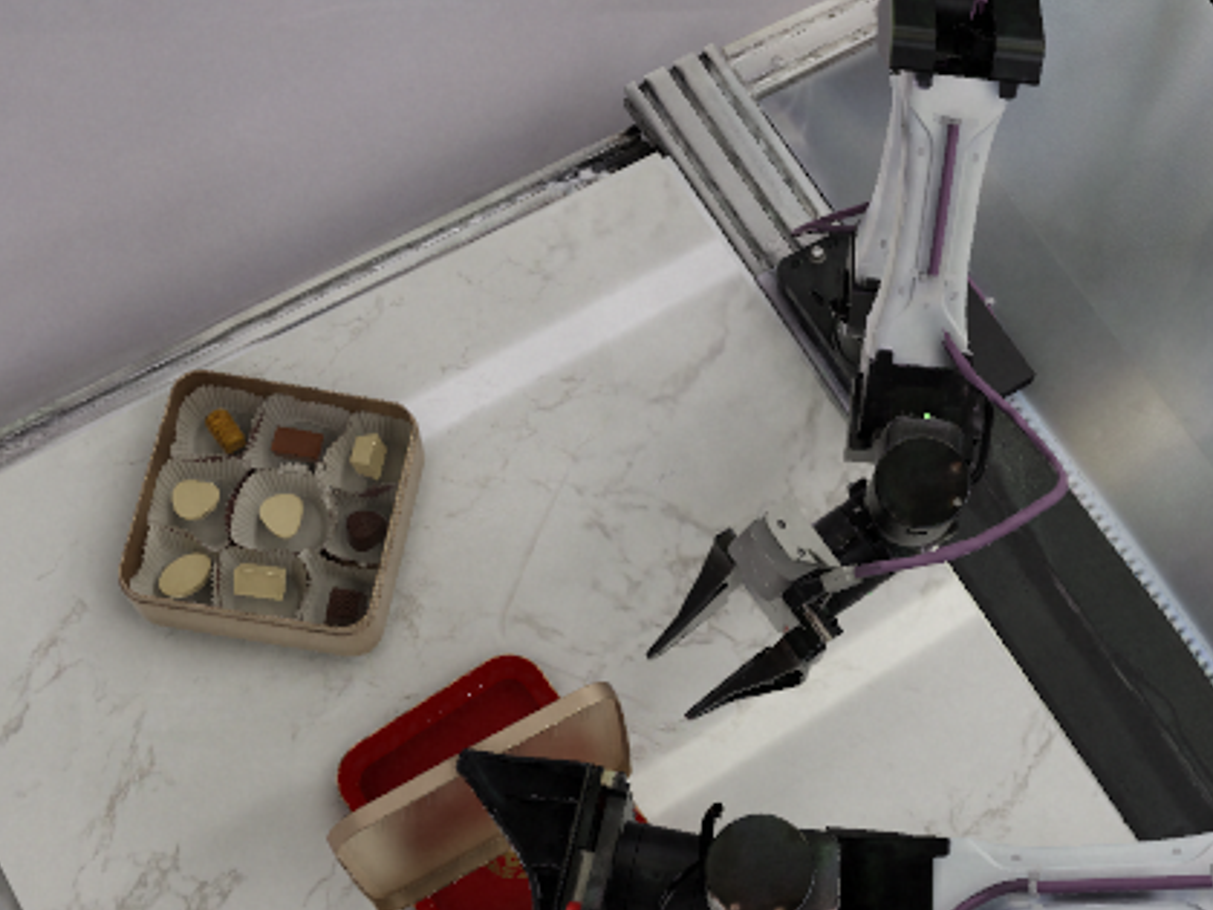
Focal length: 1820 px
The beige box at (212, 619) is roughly 0.20m across.
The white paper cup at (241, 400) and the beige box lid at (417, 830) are 0.44m apart.
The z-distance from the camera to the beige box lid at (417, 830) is 1.12m.
